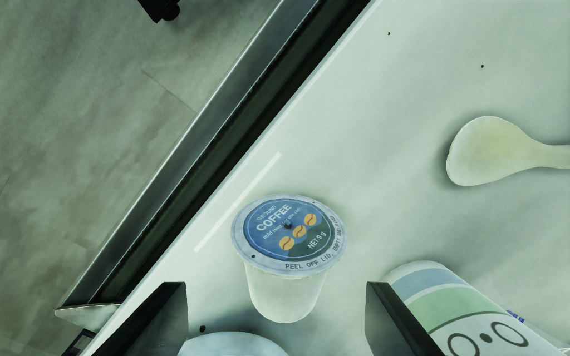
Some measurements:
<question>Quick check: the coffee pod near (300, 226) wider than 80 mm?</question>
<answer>no</answer>
